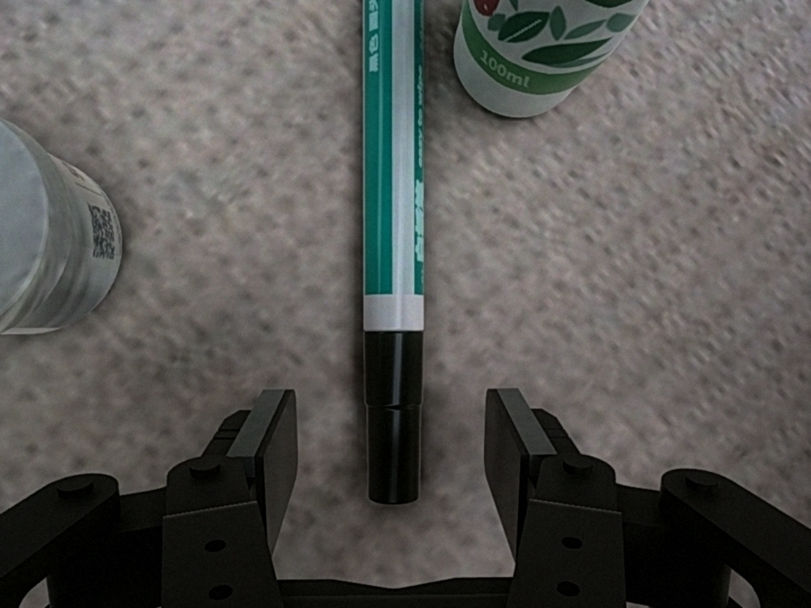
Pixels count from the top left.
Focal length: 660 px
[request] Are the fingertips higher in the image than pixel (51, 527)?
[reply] Yes.
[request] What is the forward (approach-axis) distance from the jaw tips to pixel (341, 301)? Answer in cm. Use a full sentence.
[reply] Along the gripper's pointing direction, pixel (341, 301) lies ahead of the fingertips by 3.8 cm.
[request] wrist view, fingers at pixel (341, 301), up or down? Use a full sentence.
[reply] From the wrist cam's viewpoint, getting the tool on pixel (341, 301) means going up.
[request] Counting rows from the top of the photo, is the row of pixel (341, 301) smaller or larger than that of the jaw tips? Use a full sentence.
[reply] The row number is smaller for pixel (341, 301).
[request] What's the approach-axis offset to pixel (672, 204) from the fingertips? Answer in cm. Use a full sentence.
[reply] Along where the gripper points, the separation between its tips and pixel (672, 204) is 4.6 cm.
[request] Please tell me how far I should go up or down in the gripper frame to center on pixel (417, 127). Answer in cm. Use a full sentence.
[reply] The up/down move of the end effector in its own frame that lines it up with pixel (417, 127) is 6.9 cm up.
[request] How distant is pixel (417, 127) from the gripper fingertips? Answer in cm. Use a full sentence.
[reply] Pixel (417, 127) is located 7.9 cm from the end effector's fingertips.
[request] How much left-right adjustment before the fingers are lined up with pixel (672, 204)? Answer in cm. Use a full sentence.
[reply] Laterally, pixel (672, 204) lies away from the gripper tips by 8.0 cm to the right.
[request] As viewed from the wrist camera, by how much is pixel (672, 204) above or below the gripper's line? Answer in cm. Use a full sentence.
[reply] Looking through the wrist camera, the vertical separation between the gripper's forward line and pixel (672, 204) is 4.8 cm up.
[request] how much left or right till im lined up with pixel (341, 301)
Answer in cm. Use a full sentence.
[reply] The lateral shift required before the jaws line up with pixel (341, 301) is 1.3 cm to the left.
